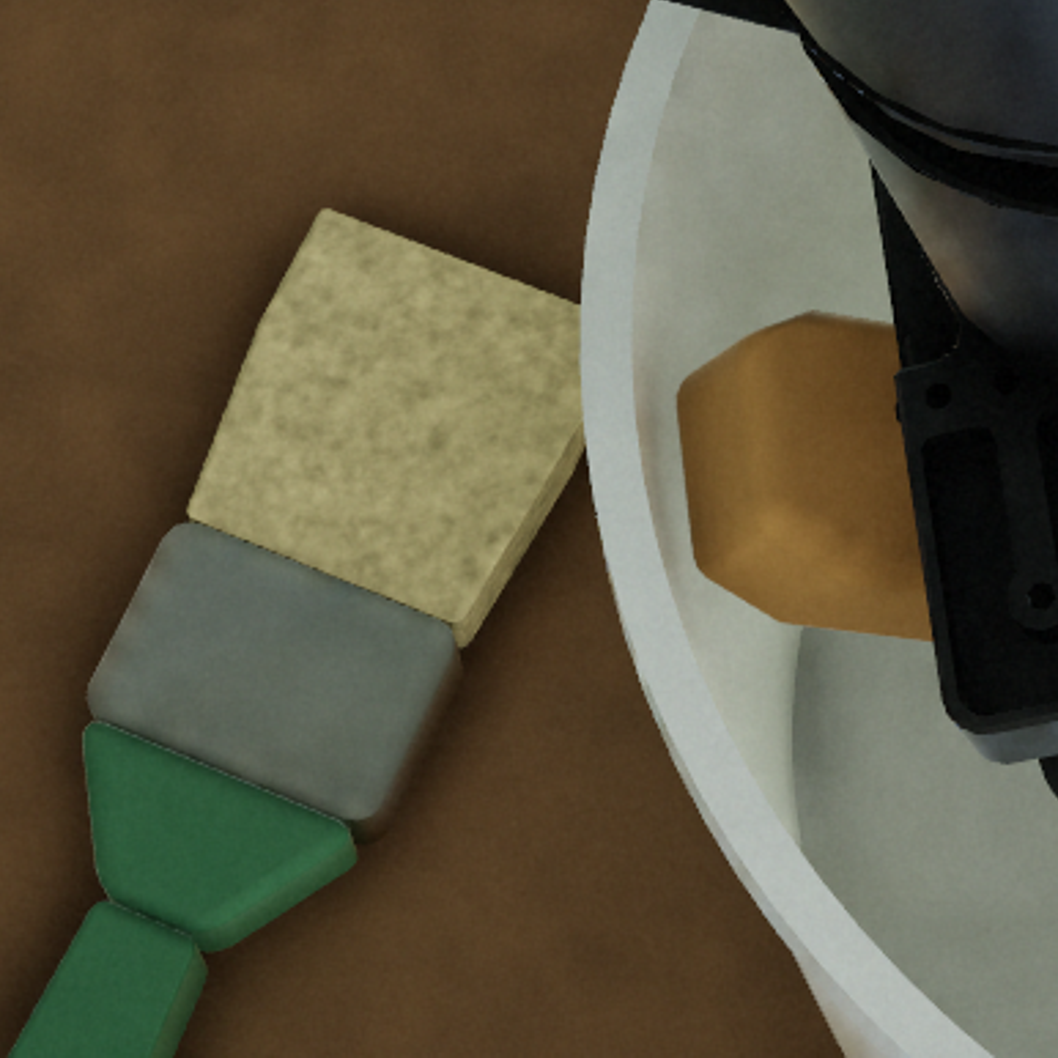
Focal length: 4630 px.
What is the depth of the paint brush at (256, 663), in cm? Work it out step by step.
Physical size ≈ 4.1 cm
Edges: (129, 603), (430, 745)
Size in the image = √((430 - 129)² + (745 - 603)²) = 333 px
Depth = focal length · physical size / size in the image = 4630 · 4.1 / 333 = 57.0 cm
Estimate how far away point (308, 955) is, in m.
0.563
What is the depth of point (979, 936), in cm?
55.2
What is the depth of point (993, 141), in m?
0.343
